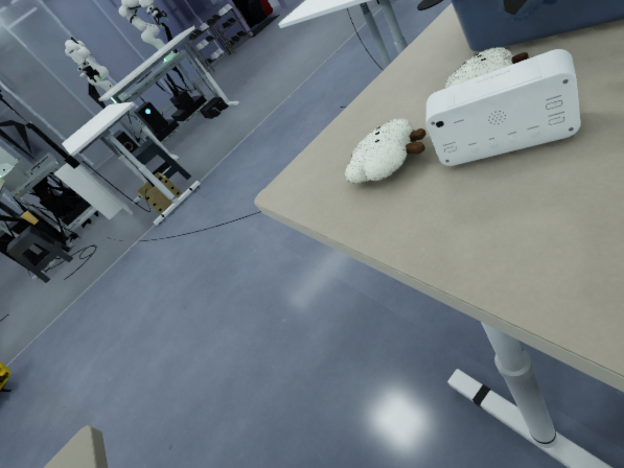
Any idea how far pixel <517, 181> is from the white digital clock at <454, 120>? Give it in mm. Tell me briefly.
The distance is about 87 millimeters.
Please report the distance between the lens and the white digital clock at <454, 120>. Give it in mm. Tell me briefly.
386 millimeters.
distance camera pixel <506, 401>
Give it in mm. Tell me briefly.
I'd estimate 1017 millimeters.
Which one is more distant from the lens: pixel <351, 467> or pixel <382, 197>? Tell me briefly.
Pixel <351, 467>, I'd say.
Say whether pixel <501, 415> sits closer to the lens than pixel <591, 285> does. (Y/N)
N
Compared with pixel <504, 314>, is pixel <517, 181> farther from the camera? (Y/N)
Y
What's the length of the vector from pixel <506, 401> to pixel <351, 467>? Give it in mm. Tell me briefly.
My estimate is 500 millimeters.
